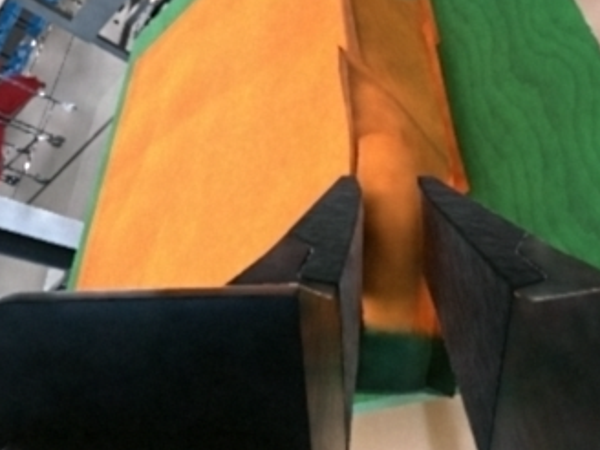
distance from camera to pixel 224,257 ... 10.7 inches.
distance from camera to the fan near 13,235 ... 57.8 inches.
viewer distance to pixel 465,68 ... 7.6 inches.
